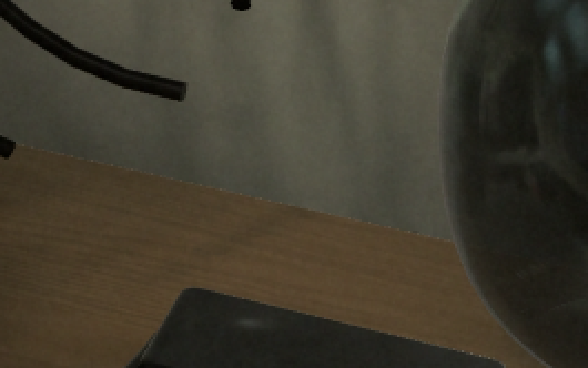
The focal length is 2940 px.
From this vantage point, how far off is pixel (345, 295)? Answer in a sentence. I'd say 79.7 centimeters.
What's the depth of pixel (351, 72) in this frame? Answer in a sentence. I'd say 90.9 centimeters.
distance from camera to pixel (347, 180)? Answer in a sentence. It's 91.8 centimeters away.
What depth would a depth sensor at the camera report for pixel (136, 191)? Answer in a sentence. I'd say 87.4 centimeters.
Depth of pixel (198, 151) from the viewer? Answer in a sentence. I'd estimate 94.2 centimeters.
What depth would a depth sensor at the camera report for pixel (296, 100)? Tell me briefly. About 92.1 centimeters.
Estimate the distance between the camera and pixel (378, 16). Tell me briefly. About 90.0 centimeters from the camera.
